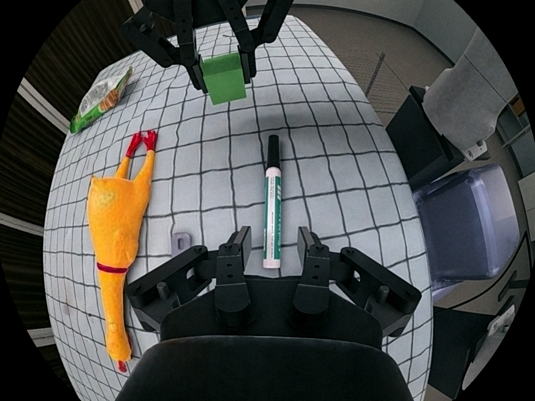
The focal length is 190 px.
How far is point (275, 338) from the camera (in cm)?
2.5
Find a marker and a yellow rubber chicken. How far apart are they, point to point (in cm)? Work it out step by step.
Marker: at (273, 183), depth ≈ 19.1 cm
Yellow rubber chicken: at (113, 254), depth ≈ 15.2 cm
Gap in the image plane ≈ 19.0 cm
Depth gap = 19.1 - 15.2 = 3.9 cm
Total distance = sqrt(gap in the image plane^2 + depth gap^2) = sqrt(19.0^2 + 3.9^2) = 19.4 cm
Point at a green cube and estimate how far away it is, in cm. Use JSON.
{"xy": [220, 68], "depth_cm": 13.5}
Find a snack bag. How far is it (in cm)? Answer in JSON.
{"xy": [101, 94], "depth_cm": 25.4}
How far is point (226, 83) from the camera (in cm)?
14.5
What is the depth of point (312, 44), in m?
0.305
